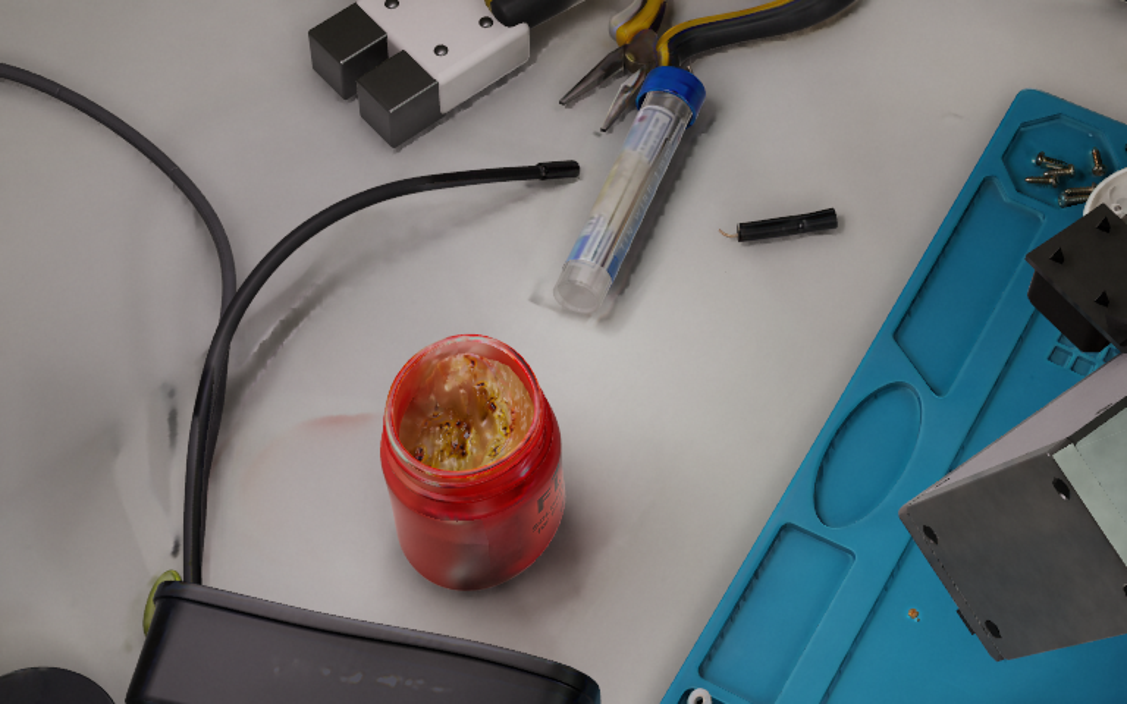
How much length does the red flux jar have? [inches]
3.2
the red flux jar how wide
[inches]
2.2
What's the straight distance from the black cable at column 49, row 85 over to the red flux jar at column 495, row 434? [inches]
9.5
Tell me: the red flux jar or the yellow black pliers, which is nearer the camera?
red flux jar
the clear plastic tube, width
[inches]
0.7
